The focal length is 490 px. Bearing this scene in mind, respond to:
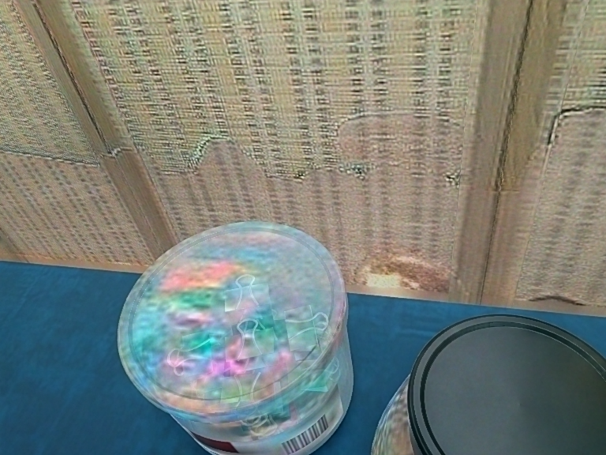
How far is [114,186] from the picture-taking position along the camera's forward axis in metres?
0.660

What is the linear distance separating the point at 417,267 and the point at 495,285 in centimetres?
9.3

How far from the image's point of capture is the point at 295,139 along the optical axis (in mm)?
513

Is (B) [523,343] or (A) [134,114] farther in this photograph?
(A) [134,114]

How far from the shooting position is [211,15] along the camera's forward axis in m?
0.440

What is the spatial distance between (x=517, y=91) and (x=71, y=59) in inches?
17.38

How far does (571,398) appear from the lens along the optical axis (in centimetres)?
13.8

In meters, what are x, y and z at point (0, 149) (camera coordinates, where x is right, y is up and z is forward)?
(-0.492, 0.126, 0.793)

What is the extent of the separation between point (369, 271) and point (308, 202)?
0.131 metres

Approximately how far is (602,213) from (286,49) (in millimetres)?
339

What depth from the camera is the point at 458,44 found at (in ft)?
1.300

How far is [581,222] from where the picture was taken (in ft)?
1.589

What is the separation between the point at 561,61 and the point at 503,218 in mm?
173

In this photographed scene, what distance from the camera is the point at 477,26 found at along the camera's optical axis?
14.90 inches

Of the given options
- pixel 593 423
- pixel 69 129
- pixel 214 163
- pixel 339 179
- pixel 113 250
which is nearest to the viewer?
pixel 593 423

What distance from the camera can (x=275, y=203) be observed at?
0.591m

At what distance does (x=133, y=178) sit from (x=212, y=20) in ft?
0.849

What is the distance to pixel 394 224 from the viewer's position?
22.06 inches

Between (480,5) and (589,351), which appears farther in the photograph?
(480,5)

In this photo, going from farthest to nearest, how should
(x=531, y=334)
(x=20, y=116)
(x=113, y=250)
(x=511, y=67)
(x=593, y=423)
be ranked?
1. (x=113, y=250)
2. (x=20, y=116)
3. (x=511, y=67)
4. (x=531, y=334)
5. (x=593, y=423)

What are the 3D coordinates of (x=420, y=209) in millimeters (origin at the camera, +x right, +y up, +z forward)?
(128, 19, 533)

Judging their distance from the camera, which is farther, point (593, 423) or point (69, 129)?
point (69, 129)

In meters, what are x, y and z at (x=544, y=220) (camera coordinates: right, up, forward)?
(0.246, 0.007, 0.496)
